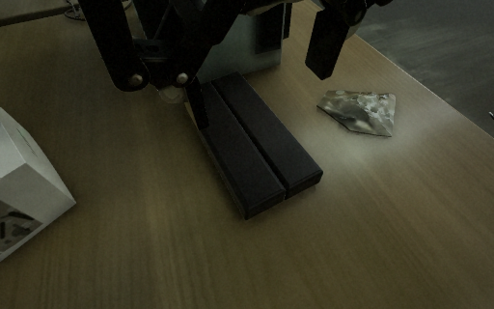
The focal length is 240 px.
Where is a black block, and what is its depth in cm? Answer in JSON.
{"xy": [255, 160], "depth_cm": 18.7}
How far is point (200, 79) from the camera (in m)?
0.258
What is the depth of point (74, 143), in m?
0.225
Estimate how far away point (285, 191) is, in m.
0.172
